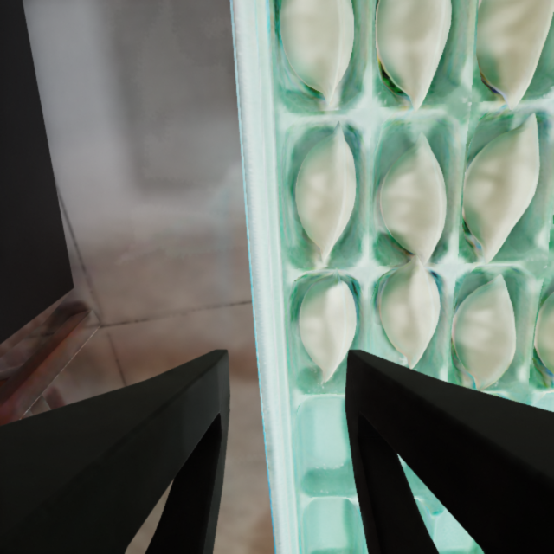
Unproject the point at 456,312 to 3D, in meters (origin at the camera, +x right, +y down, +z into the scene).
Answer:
(0.081, 0.016, 0.198)

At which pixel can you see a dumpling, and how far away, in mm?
(318, 34), 151 mm

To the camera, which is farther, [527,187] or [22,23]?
[22,23]

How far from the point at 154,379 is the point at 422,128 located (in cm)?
15.7

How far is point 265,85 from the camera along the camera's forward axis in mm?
154

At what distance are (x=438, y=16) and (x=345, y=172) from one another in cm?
5.7

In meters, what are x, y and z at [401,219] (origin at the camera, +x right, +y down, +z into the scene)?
(0.049, -0.023, 0.176)

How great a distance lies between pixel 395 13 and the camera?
152 millimetres

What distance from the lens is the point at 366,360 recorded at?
7.7 cm

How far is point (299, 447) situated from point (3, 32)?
606mm

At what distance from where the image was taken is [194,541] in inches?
2.70

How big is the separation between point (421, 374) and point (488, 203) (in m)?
0.129

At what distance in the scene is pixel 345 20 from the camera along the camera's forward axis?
0.487 ft

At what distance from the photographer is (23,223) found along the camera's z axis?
58.0 centimetres

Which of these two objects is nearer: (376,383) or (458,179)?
(376,383)

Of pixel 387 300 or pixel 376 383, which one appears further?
pixel 387 300

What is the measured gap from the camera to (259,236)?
0.546 ft

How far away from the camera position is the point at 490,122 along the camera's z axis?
0.175 meters
